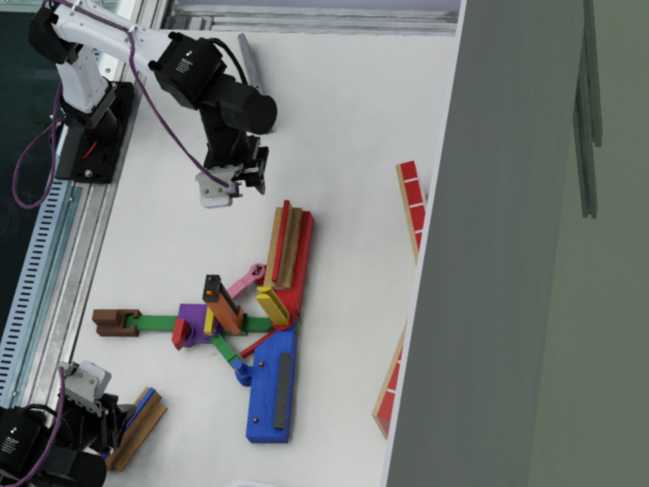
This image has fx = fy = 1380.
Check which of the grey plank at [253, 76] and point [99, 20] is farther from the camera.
Probably the grey plank at [253, 76].

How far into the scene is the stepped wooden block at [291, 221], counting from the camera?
It's about 2.20 metres away.

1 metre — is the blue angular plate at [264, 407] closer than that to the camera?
No.

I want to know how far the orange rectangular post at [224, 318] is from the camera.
Estimated at 2.12 metres.

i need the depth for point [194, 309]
I'd estimate 2.19 metres.

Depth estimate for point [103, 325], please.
The depth is 2.22 metres.

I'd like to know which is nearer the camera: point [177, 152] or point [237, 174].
Closer: point [237, 174]

